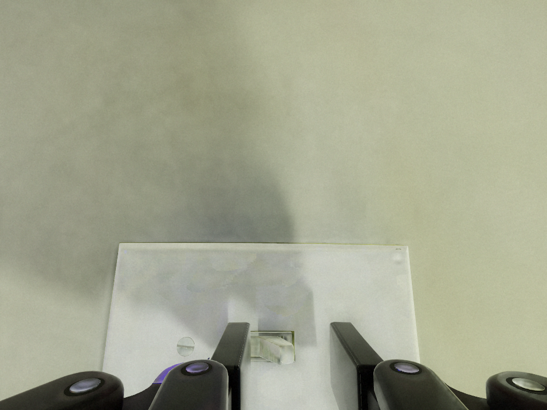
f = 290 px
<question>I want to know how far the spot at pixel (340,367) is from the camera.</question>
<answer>8.0 cm</answer>
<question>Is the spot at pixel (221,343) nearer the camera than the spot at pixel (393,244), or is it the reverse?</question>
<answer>the spot at pixel (221,343)</answer>
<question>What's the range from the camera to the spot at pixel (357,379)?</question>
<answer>6.4 cm</answer>
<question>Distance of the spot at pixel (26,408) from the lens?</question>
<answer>4.4 cm</answer>
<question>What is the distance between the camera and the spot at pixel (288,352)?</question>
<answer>10.3 cm</answer>
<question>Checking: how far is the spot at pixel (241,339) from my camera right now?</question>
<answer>8.1 cm</answer>
